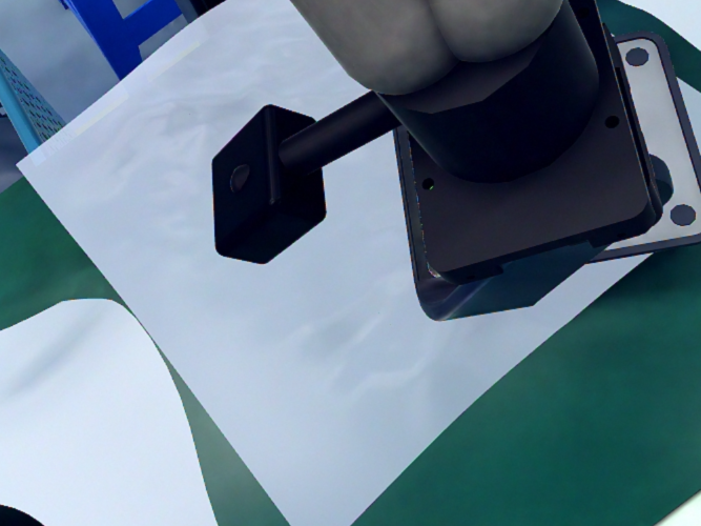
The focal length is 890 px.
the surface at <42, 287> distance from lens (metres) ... 0.56
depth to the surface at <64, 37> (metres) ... 1.68
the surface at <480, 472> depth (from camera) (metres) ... 0.45
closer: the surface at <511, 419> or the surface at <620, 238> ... surface at <620, 238>
